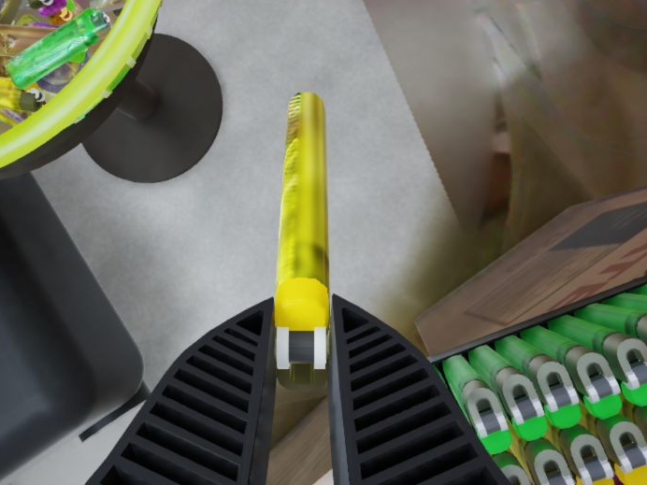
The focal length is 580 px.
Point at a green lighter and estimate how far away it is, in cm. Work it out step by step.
Location: (56, 53)
Opposite edges: (11, 78), (107, 15)
Size in the image = sqrt((107 - 11)**2 + (78 - 15)**2) = 115 px
Real size ~ 7.8 cm
Distance = focal length * real size / size in the image = 580 * 7.8 / 115 = 39.3 cm
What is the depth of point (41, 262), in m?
0.65
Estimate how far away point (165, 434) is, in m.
0.09
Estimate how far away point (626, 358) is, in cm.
18.3
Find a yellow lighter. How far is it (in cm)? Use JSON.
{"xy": [300, 356], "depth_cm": 10.5}
